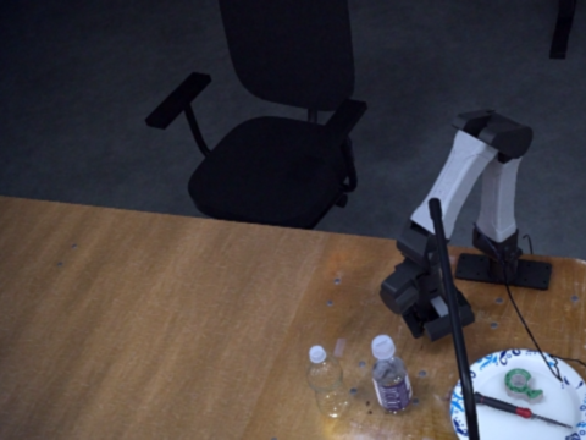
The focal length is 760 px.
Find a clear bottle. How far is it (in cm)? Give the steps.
Pixel: (326, 370)
Opposite edges: (313, 390), (343, 379)
Size in pixels = sqrt((343 - 313)^2 + (390 - 379)^2) = 32 px
Physical size: about 5.6 cm
Depth = focal length * physical size / size in pixels = 760 * 5.6 / 32 = 133.0 cm
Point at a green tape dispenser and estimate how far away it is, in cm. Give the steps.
Pixel: (526, 390)
Opposite edges: (509, 370), (534, 404)
Size in pixels = sqrt((534 - 509)^2 + (404 - 370)^2) = 42 px
Physical size: about 7.6 cm
Depth = focal length * physical size / size in pixels = 760 * 7.6 / 42 = 137.5 cm
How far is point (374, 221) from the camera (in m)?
2.853
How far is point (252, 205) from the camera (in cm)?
230.7
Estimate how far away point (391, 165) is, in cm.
306.1
